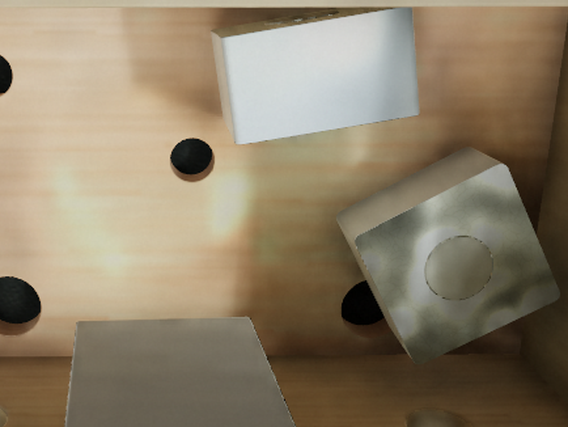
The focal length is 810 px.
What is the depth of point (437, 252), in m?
0.186
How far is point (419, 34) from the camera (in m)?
0.192
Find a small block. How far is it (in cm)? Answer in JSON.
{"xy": [487, 258], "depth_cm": 18.7}
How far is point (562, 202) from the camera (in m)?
0.194
